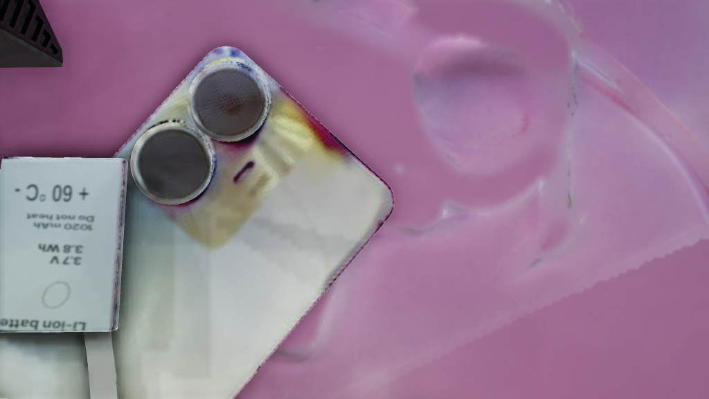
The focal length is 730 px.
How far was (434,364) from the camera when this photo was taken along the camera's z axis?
23.1cm

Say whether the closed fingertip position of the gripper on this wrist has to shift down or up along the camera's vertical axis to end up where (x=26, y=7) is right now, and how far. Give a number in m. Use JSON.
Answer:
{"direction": "up", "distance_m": 0.056}

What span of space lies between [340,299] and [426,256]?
31 millimetres

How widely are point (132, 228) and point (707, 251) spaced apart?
0.619ft

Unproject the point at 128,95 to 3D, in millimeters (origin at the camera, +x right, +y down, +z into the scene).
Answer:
(-69, -32, 222)

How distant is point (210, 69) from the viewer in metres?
0.221

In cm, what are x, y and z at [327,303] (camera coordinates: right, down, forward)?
(-0.8, 3.3, 22.7)

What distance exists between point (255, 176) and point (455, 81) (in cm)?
7.2

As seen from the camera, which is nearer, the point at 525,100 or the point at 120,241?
the point at 120,241

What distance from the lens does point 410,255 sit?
0.231 m

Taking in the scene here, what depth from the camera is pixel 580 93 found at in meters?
0.242

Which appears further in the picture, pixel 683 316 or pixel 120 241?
pixel 683 316

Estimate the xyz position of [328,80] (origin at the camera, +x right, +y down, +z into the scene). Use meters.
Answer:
(-0.008, -0.038, 0.231)

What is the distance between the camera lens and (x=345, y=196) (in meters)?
0.227

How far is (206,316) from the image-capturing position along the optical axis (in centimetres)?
22.0

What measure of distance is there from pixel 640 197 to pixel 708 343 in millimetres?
54

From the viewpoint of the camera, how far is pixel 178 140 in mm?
219

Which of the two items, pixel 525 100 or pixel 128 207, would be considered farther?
pixel 525 100

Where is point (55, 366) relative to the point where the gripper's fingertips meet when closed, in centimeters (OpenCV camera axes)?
(0.0, 3.8, 1.3)

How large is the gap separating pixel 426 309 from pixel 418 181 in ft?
0.134

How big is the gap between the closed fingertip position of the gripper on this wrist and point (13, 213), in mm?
14

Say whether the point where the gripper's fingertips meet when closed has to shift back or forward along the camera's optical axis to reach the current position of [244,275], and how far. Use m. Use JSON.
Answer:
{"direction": "forward", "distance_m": 0.022}

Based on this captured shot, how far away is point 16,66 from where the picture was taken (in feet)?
0.608

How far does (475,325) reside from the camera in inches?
9.18

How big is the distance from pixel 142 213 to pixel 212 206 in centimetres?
2.1
